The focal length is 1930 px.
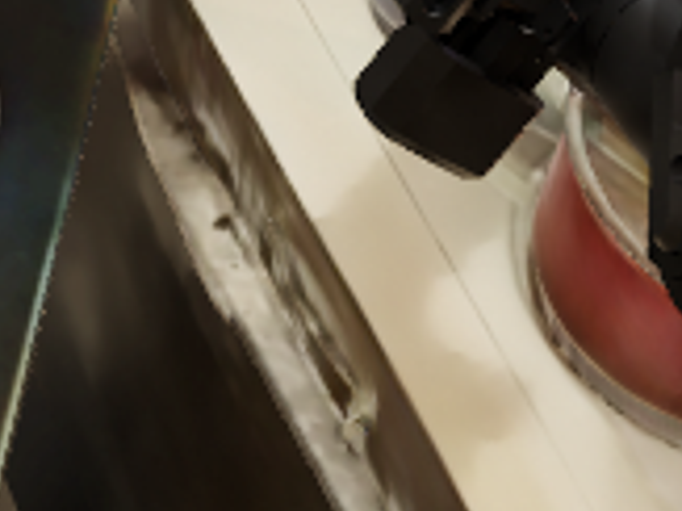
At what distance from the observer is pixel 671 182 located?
53.0 cm

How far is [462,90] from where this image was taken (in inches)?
26.59

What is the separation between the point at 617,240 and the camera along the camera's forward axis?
900mm

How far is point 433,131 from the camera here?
2.240 feet

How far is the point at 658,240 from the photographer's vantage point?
21.11 inches

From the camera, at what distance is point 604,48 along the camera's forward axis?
607mm

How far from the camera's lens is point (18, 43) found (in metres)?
0.927
